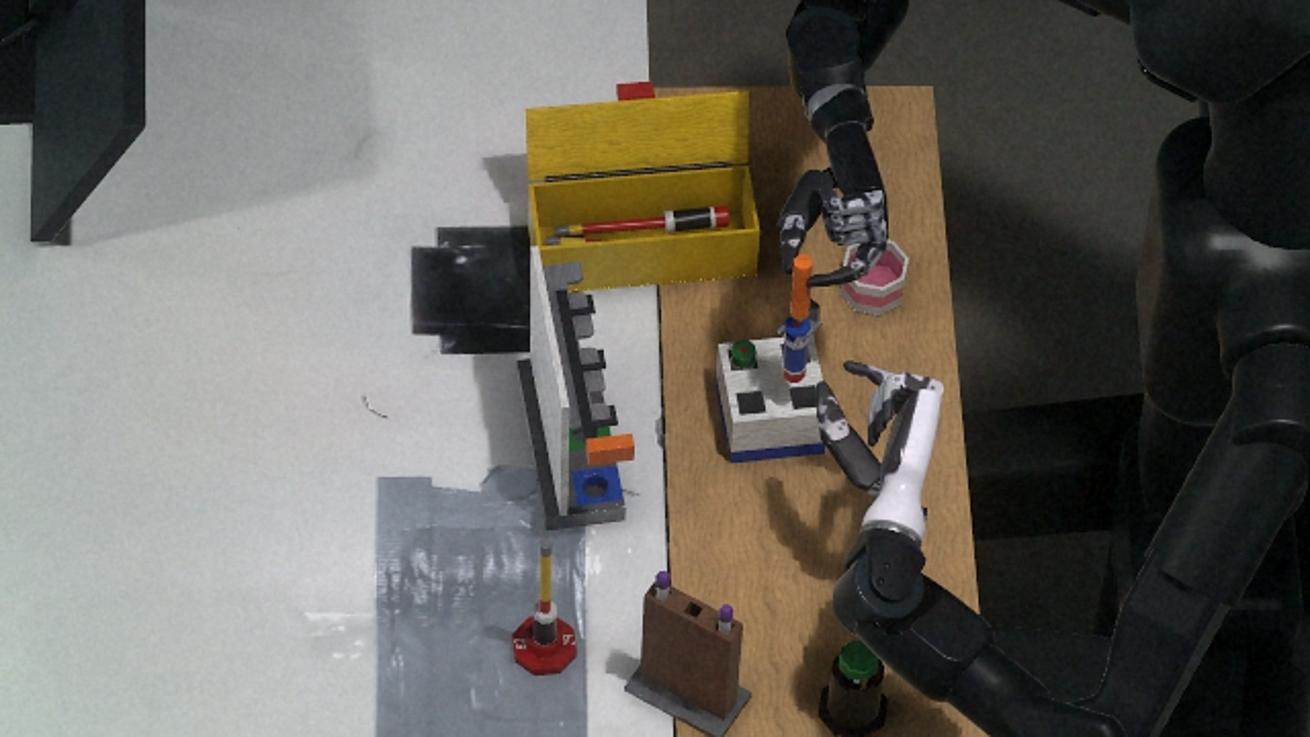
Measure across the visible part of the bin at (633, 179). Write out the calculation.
Actual size ≈ 21.3 cm
Edge pixels: (528, 193), (749, 175)
Apparent size = √((749 − 528)² + (193 − 175)²) = 222 px
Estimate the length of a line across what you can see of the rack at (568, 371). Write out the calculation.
Actual size ≈ 24.2 cm
Edge pixels: (548, 266), (596, 523)
Apparent size = √((596 − 548)² + (523 − 266)²) = 261 px
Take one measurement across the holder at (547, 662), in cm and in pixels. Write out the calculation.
Actual size ≈ 5.5 cm
Edge pixels: (514, 645), (575, 645)
Apparent size = 575 − 514 = 61 px
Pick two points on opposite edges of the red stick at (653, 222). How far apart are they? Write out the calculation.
Actual size ≈ 16.9 cm
Edge pixels: (554, 232), (728, 215)
Apparent size = √((728 − 554)² + (232 − 215)²) = 175 px
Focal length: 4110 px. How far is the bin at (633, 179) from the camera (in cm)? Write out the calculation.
Depth = focal length × actual size / apparent size = 4110 × 21.3 / 222 = 394.3 cm
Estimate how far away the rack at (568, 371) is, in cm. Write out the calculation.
Depth = focal length × actual size / apparent size = 4110 × 24.2 / 261 = 381.1 cm
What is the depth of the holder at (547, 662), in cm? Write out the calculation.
Depth = focal length × actual size / apparent size = 4110 × 5.5 / 61 = 370.6 cm
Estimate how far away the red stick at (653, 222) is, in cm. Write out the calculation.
Depth = focal length × actual size / apparent size = 4110 × 16.9 / 175 = 396.9 cm
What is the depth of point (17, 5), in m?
4.03
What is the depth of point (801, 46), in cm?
369.1
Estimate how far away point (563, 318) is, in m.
3.72
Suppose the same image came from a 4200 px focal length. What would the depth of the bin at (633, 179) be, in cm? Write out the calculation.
Depth = focal length × actual size / apparent size = 4200 × 21.3 / 222 = 403.0 cm
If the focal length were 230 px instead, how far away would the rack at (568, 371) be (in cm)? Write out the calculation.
Depth = focal length × actual size / apparent size = 230 × 24.2 / 261 = 21.3 cm
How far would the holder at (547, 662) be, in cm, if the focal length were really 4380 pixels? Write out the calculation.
Depth = focal length × actual size / apparent size = 4380 × 5.5 / 61 = 394.9 cm
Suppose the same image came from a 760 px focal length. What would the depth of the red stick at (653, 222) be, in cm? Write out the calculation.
Depth = focal length × actual size / apparent size = 760 × 16.9 / 175 = 73.4 cm
